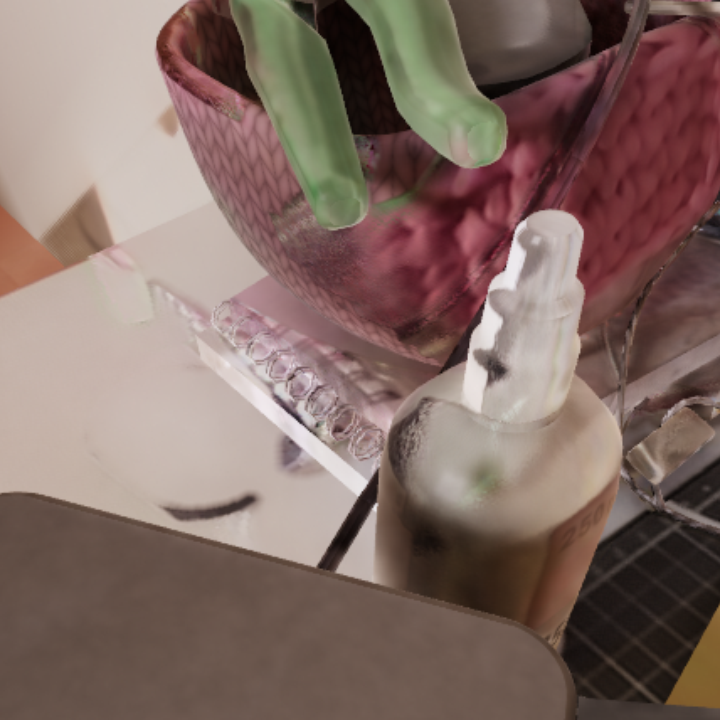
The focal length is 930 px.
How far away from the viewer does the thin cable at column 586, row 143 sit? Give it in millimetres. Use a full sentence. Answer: The thin cable at column 586, row 143 is at a depth of 245mm.
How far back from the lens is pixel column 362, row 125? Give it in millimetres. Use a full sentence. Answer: Seen from the camera, pixel column 362, row 125 lies at a depth of 396mm.
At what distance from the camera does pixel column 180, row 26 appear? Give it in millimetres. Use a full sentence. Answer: Looking through the camera, pixel column 180, row 26 is about 318mm away.
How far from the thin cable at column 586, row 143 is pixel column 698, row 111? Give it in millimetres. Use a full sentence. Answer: The segment joining pixel column 698, row 111 and the thin cable at column 586, row 143 has a length of 60mm.
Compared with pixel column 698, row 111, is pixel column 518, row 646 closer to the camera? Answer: Yes.
